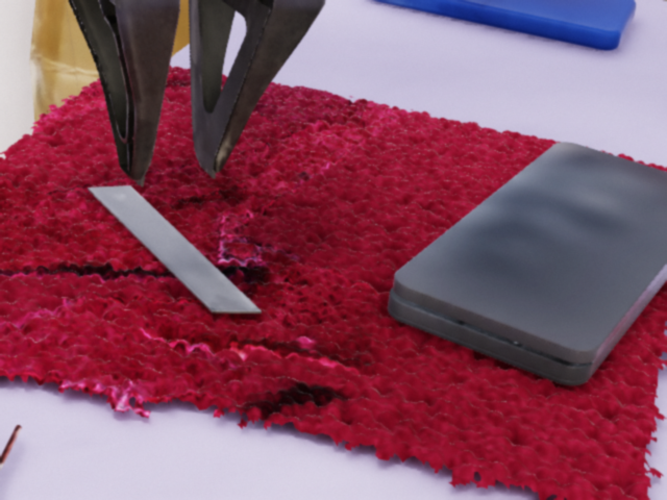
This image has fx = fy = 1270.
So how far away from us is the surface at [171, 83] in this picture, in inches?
approximately 23.2in
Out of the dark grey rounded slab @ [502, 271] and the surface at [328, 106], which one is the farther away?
the surface at [328, 106]
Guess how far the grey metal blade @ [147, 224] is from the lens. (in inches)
approximately 18.1in
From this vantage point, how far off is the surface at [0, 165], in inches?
approximately 19.5in
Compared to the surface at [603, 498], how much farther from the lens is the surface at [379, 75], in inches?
approximately 11.6in
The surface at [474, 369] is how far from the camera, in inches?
approximately 16.0in
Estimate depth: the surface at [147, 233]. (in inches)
approximately 17.9in
